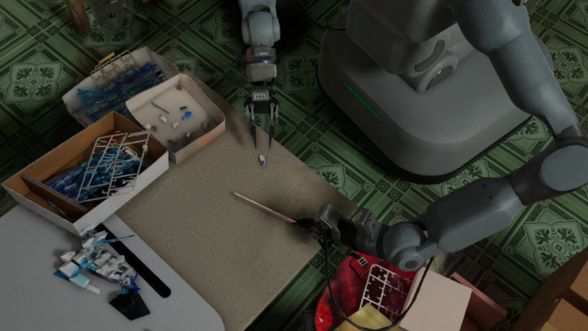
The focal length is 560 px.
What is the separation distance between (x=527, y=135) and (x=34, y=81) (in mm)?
1634

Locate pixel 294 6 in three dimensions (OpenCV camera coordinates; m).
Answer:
(0.001, -0.574, 2.039)

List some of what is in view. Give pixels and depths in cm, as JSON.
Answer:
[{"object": "white cardboard parts tray", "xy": [164, 96], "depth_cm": 156.1}]

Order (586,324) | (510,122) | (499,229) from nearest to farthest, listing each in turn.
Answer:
1. (499,229)
2. (586,324)
3. (510,122)

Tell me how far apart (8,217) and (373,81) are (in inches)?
39.44

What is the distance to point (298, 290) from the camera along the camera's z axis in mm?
1556

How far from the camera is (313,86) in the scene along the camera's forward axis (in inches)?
75.07

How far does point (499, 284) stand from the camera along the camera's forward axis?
1.58m

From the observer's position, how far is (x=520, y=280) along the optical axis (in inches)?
62.71

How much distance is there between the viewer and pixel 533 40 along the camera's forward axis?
1.05m

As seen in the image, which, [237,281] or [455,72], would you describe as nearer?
[237,281]

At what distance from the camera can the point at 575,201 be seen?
172.6 cm

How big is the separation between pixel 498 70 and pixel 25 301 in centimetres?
110.0

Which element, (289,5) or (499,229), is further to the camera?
(289,5)

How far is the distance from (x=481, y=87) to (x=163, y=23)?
3.690 ft

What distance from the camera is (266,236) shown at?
1.36 metres

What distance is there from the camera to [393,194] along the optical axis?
5.626 feet

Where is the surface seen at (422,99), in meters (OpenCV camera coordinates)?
(0.354, -0.181, 1.557)
